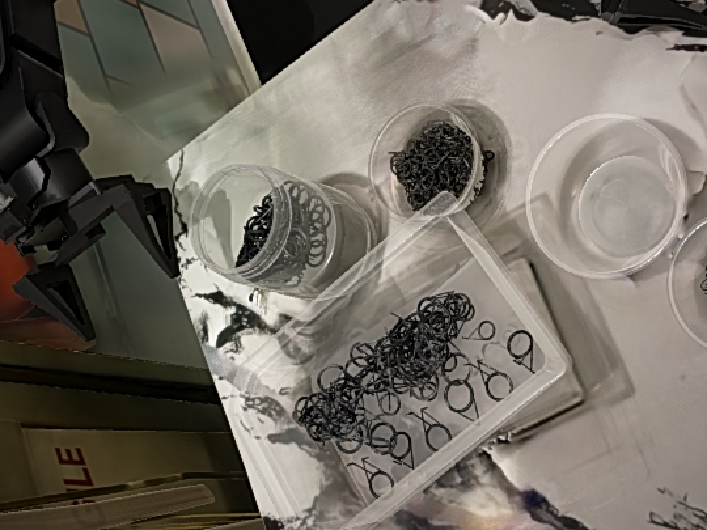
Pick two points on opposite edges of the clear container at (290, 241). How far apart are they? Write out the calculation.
Physical span ≈ 11.5 cm
Opposite edges: (192, 204), (332, 251)
Apparent span = √((332 − 192)² + (251 − 204)²) = 148 px
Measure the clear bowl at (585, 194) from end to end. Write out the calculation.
Physical span ≈ 12.0 cm
Opposite edges: (606, 112), (606, 278)
Apparent span = 278 − 112 = 166 px
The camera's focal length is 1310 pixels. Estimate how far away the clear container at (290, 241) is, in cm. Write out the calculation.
Distance from the camera = focal length × physical span / apparent span = 1310 × 11.5 / 148 = 101.8 cm
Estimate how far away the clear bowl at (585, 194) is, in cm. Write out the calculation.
Distance from the camera = focal length × physical span / apparent span = 1310 × 12.0 / 166 = 94.7 cm
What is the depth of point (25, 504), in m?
1.023
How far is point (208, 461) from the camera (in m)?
1.288
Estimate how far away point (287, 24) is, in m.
1.803
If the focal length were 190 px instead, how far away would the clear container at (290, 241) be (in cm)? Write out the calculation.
Distance from the camera = focal length × physical span / apparent span = 190 × 11.5 / 148 = 14.8 cm
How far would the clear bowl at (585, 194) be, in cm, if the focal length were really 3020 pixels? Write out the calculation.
Distance from the camera = focal length × physical span / apparent span = 3020 × 12.0 / 166 = 218.3 cm
